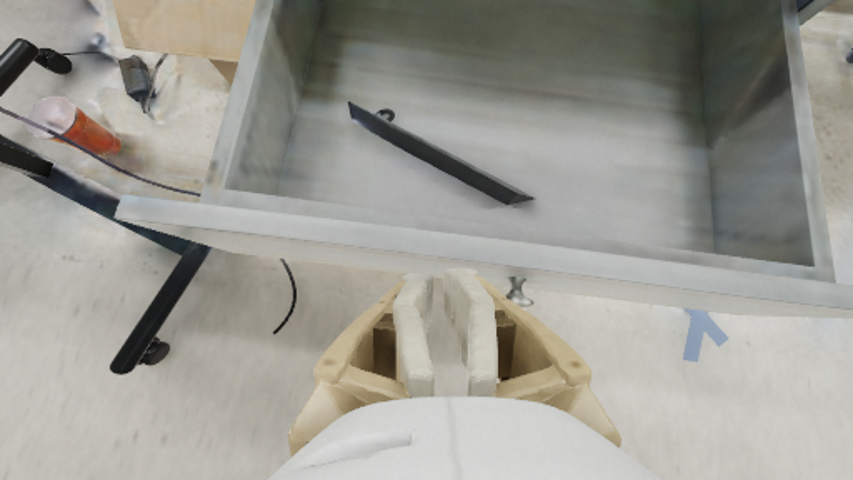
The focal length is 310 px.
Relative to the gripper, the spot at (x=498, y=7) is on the right.
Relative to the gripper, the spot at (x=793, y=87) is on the right.
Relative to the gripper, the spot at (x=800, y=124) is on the right.
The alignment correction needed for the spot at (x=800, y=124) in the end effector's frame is 13.5in right and 3.4in up.
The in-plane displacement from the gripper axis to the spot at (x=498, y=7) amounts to 3.5in right and 9.1in up.
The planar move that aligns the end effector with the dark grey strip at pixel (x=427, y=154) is 0.2in left and 2.2in up.
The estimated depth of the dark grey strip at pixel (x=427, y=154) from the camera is 13.4in.
